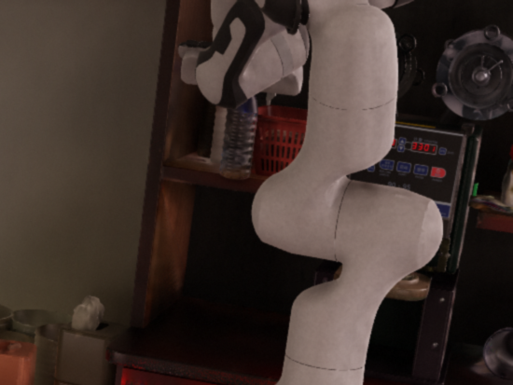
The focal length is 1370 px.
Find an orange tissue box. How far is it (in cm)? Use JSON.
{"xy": [8, 378], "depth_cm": 249.8}
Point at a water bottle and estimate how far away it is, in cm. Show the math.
Location: (239, 167)
Endpoints: (224, 135), (254, 138)
Size in pixels = √((254 - 224)² + (138 - 135)²) = 30 px
Actual size ≈ 5.2 cm
Depth = focal length · actual size / size in pixels = 1370 · 5.2 / 30 = 237.5 cm
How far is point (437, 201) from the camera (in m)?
2.296
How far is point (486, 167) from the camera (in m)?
2.588
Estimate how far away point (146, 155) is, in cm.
317.8
